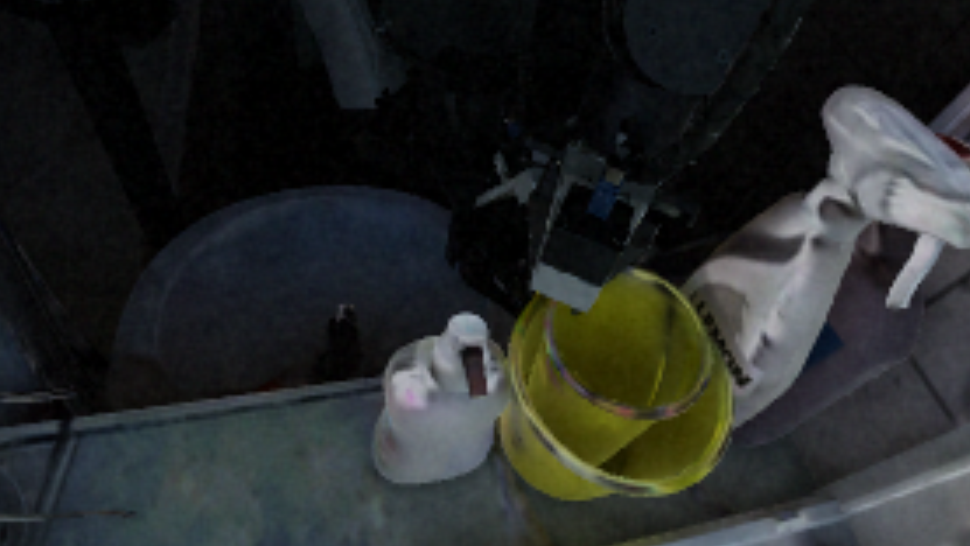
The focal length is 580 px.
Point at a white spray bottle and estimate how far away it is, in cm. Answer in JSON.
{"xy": [786, 257], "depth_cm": 34.6}
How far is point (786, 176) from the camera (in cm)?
147.0
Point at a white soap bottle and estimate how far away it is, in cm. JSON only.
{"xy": [449, 446], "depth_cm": 36.8}
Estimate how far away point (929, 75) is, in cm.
111.0
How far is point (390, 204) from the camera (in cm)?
82.0
